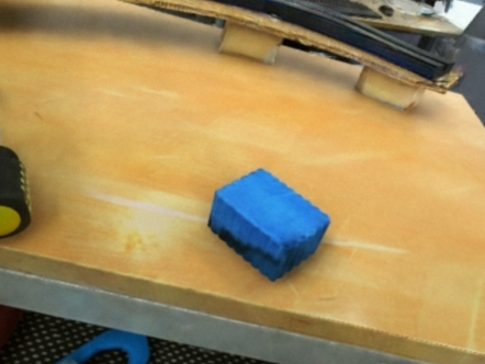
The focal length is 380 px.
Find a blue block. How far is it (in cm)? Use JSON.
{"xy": [282, 231], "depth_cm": 21.9}
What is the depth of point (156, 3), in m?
0.413
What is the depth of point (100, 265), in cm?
21.0
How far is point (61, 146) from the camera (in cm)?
27.8
